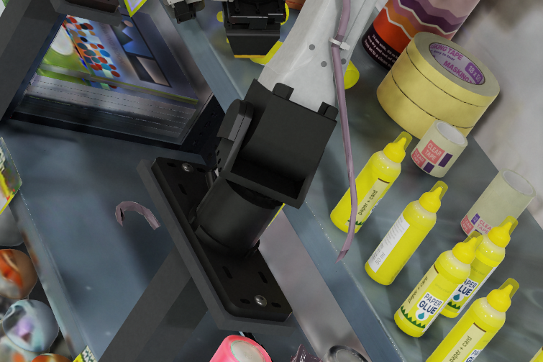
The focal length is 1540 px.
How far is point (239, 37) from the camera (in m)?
1.688
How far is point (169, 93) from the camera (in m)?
2.320
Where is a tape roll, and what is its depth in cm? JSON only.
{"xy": [410, 111], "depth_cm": 181.3}
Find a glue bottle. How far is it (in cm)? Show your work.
Position in the image: (439, 291)
Opposite edges: (422, 278), (449, 300)
Size in the image = √((449 - 422)² + (300 - 278)²) = 35 px
Real size ≈ 3.2 cm
Depth = focal length · real size / size in the image = 1540 · 3.2 / 35 = 140.8 cm
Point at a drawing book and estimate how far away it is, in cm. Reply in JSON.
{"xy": [179, 119], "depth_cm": 234.6}
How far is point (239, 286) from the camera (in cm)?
134.4
